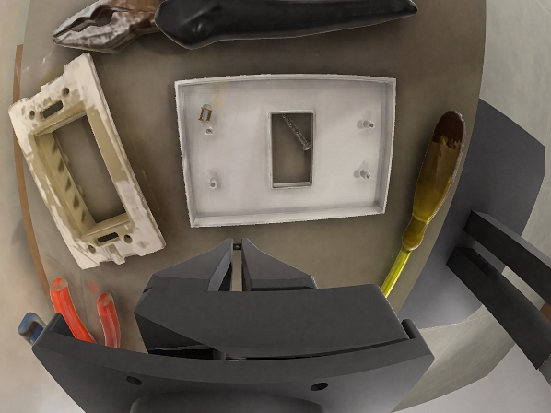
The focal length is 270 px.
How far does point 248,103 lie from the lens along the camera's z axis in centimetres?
13.5

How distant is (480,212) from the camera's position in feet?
1.69

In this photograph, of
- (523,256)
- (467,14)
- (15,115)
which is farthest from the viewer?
(523,256)

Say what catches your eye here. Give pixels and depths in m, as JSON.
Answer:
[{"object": "white cover plate", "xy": [241, 170], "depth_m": 0.150}, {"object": "yellow screwdriver", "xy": [438, 184], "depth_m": 0.150}]

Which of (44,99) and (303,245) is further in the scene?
(303,245)

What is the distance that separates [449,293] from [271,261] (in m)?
0.74

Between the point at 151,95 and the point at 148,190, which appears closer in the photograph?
the point at 151,95

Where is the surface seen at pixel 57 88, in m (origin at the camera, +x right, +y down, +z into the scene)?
(-0.116, -0.062, 0.099)

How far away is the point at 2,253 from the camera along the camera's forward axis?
0.442 feet

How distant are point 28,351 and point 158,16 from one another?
0.32m

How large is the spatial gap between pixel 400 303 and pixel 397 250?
0.07 m

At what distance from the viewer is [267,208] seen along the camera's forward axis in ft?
0.53

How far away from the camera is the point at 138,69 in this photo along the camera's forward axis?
12.1 centimetres

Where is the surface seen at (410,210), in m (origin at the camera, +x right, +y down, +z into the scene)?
(0.100, 0.005, 0.181)

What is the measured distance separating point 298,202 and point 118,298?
0.16 meters

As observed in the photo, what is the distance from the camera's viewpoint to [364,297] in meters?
0.07

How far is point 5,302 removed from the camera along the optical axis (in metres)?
0.14

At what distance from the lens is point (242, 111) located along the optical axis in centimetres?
13.7
